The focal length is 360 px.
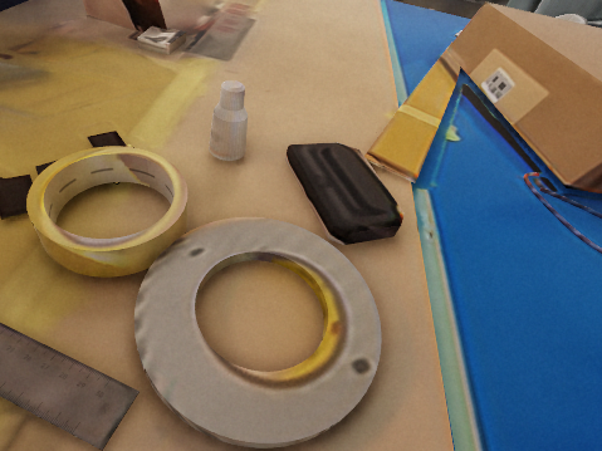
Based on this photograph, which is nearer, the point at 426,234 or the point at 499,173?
the point at 426,234

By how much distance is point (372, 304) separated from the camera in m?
0.218

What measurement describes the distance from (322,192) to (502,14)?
1.621 feet

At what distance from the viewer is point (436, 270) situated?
0.281 meters

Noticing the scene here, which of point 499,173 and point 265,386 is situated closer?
point 265,386

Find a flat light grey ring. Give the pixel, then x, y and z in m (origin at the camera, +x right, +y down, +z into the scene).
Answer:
(347, 373), at (0.023, 0.075, 0.184)

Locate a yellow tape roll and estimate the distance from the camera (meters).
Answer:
[143, 163], 0.236 meters

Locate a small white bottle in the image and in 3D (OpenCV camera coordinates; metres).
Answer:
(225,137), at (-0.061, -0.070, 0.280)

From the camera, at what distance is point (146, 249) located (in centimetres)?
19.4

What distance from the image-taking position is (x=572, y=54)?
18.21 inches

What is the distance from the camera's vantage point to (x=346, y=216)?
0.255 meters

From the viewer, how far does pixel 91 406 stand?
0.151 metres

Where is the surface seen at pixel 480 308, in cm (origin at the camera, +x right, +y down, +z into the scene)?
(12.6, 5.9, 26.5)

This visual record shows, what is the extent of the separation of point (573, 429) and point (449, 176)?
9.07 inches

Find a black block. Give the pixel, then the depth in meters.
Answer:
(314, 166), 0.288 meters

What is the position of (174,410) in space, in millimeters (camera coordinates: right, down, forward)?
(-58, 83, 156)

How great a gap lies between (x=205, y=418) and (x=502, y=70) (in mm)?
578

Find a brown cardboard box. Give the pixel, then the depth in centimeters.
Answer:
(546, 87), 45.9 centimeters

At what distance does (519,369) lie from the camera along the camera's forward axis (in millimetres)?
238

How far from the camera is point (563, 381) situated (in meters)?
0.240

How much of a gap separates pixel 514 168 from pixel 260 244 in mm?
331

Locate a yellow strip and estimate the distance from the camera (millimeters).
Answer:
[401, 155], 356 millimeters

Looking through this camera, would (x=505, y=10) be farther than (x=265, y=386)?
Yes
